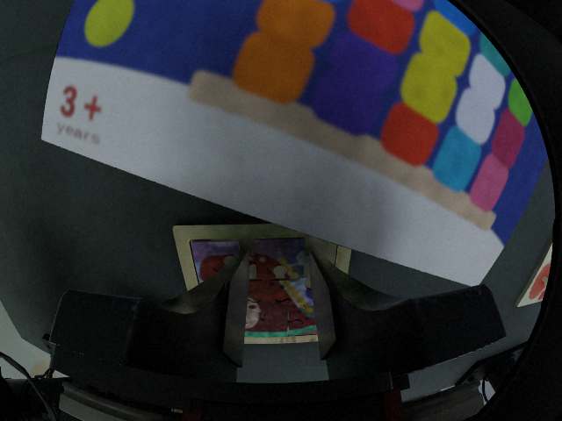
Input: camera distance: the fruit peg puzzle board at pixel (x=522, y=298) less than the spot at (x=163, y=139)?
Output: No
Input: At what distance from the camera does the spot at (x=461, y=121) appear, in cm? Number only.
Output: 7.1
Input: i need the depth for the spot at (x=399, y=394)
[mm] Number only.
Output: 26
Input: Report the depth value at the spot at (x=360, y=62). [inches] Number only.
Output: 2.5
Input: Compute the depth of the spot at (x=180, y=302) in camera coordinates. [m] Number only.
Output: 0.074
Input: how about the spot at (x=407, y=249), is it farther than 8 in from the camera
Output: No
